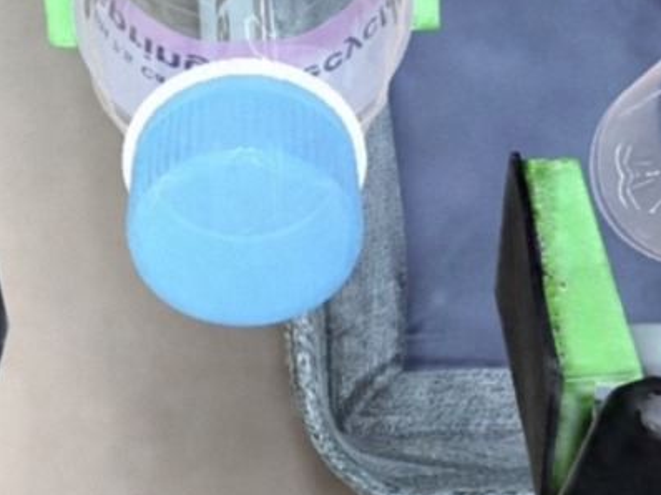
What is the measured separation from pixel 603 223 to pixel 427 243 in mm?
66

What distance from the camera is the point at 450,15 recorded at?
1.623 ft

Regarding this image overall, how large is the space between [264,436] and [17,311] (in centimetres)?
10.5

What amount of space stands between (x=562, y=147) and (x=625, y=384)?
37.9 centimetres

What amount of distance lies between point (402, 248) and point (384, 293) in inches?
0.71

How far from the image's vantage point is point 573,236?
140mm

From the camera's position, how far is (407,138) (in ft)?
1.606

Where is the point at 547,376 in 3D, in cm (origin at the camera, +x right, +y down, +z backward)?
(2.1, 1.2, -12.7)

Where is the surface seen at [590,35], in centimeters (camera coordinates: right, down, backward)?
(9.8, -8.0, -49.5)

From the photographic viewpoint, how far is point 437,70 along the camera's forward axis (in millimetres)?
493

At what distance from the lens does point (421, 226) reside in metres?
0.486

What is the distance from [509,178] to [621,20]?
1.193ft

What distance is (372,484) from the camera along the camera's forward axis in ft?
1.306

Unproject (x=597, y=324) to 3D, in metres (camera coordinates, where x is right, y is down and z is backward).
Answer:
(0.026, 0.008, -0.130)

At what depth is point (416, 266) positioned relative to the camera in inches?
19.08

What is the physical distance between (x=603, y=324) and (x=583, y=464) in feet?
0.069

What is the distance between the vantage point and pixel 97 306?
0.485 m

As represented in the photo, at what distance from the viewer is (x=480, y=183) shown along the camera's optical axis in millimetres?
489
